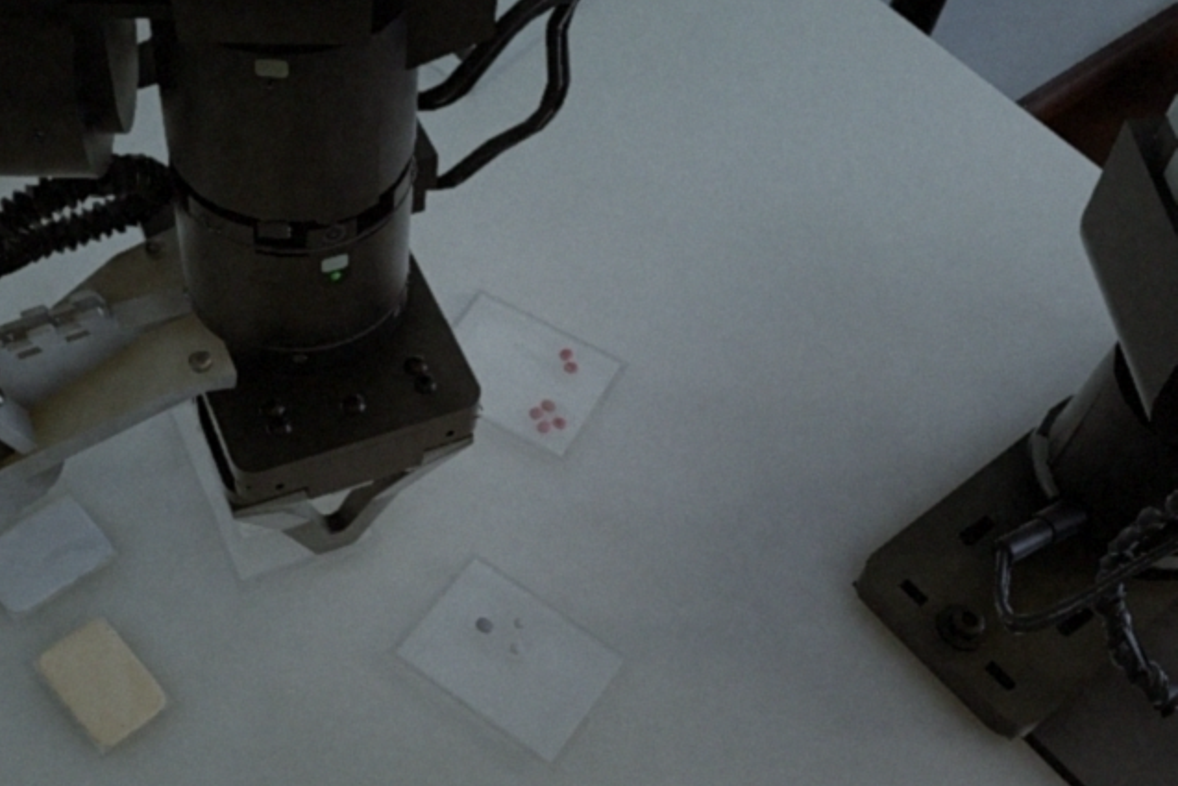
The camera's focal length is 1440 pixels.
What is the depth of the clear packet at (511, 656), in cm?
43.8
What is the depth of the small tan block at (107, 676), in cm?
41.4
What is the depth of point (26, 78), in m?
0.28
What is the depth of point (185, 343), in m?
0.36
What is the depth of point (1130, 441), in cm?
43.1
